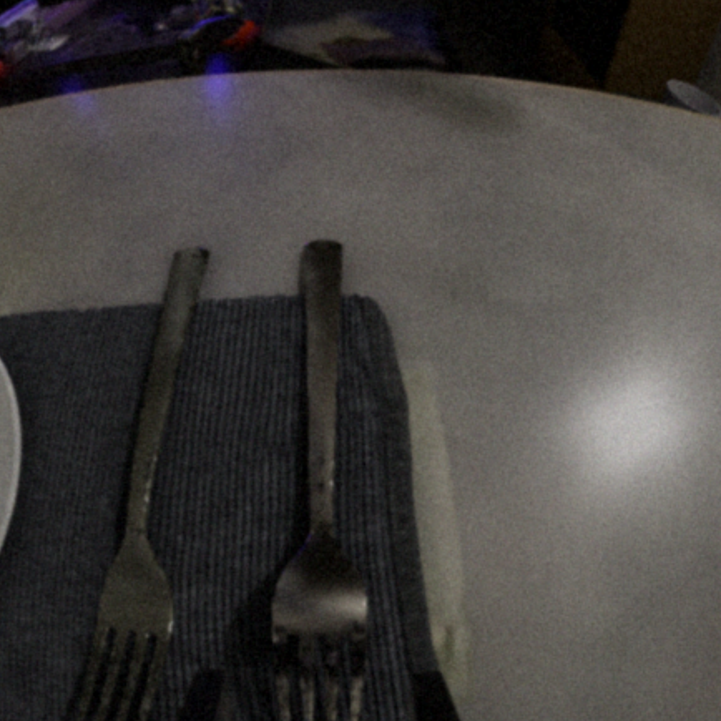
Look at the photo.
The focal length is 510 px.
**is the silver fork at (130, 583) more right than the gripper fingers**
no

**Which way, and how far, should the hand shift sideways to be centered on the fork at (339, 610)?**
Should be 0.5cm right.

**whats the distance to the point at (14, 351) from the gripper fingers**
The gap is 17.7cm.

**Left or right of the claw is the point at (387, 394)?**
Confirmed: right.

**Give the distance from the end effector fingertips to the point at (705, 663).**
Close to 13.8cm.

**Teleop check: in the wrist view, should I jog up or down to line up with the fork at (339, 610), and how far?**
Approximately 1.3cm up.

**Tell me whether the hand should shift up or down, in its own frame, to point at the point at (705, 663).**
Shift down.

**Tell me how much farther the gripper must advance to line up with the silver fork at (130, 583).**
Something like 4.0cm.

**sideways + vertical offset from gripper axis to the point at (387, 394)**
Shift 2.3cm right and 6.6cm up.

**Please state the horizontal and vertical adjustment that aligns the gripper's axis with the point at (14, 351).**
You'd move 13.0cm left and 8.1cm up.

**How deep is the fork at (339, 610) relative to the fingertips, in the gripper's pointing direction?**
I'd say 2.2cm.

